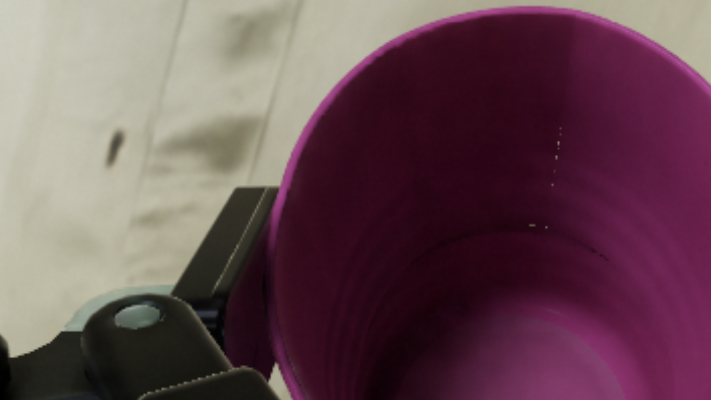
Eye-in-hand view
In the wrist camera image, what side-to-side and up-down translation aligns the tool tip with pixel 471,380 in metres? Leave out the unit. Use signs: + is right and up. (-0.011, -0.050)
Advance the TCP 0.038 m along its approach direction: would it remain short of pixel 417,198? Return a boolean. False
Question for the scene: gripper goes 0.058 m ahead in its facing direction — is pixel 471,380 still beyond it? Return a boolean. False
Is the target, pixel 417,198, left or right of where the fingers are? left
